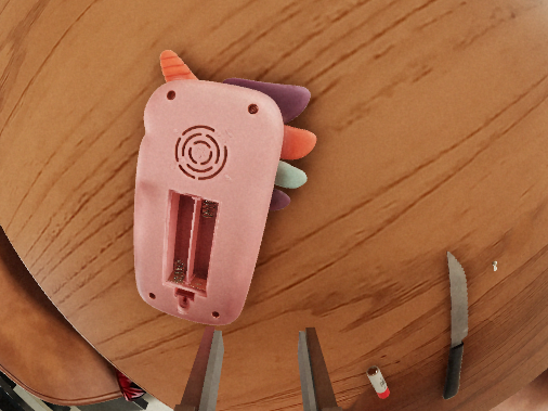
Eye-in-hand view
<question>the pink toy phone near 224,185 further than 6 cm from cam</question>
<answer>Yes</answer>
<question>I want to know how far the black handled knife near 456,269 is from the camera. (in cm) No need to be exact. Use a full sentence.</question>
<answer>The estimated depth of the black handled knife near 456,269 from the camera is 15 cm.</answer>
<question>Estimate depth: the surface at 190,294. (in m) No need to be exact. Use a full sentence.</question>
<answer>Seen from the camera, the surface at 190,294 lies at a depth of 0.14 m.</answer>
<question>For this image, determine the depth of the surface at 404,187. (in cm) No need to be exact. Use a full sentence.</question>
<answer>The surface at 404,187 appears at a camera distance of 14 cm.</answer>
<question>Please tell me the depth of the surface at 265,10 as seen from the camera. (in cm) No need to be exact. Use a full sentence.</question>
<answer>Measured from the camera, the surface at 265,10 is 11 cm away.</answer>
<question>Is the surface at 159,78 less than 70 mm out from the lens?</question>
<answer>No</answer>
